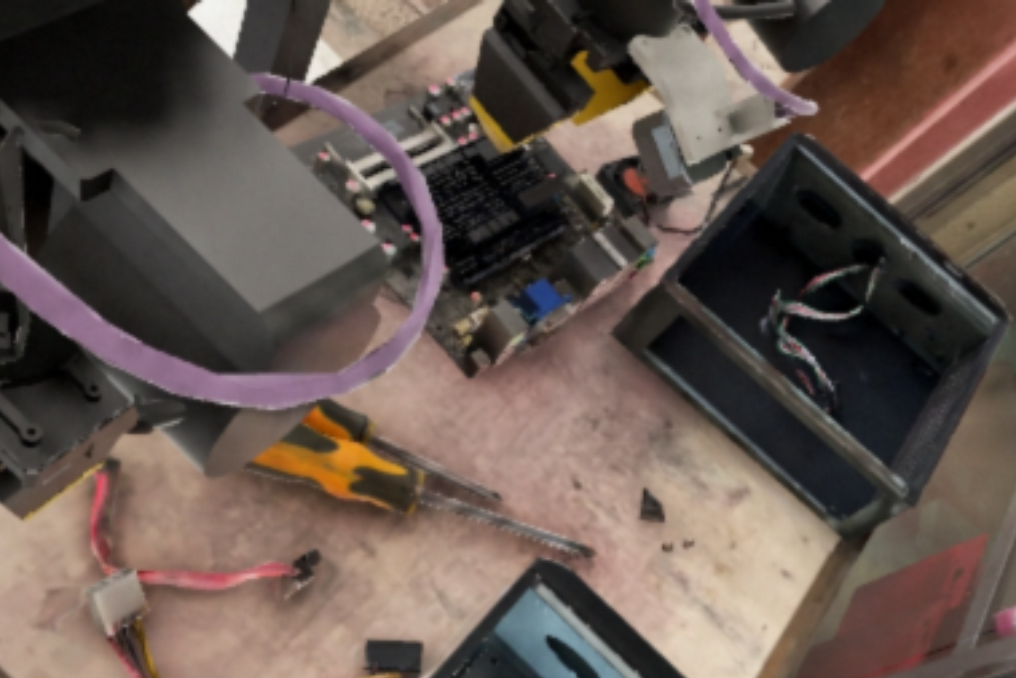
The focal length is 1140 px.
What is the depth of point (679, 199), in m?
0.76
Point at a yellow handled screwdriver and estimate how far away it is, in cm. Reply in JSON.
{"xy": [320, 419], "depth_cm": 55.2}
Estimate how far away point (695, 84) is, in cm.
57.6
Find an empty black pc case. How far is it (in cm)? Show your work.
Position in the image: (827, 368)
Endpoints: (705, 228), (948, 443)
Size in the image = sqrt((948 - 705)**2 + (443 - 228)**2) = 324 px
Real size ~ 18.9 cm
Distance from the camera = focal length * real size / size in the image = 1140 * 18.9 / 324 = 66.5 cm
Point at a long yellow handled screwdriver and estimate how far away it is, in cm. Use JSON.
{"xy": [288, 462], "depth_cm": 52.7}
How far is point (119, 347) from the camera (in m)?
0.20
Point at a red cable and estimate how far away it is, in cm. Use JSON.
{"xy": [293, 577], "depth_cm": 50.8}
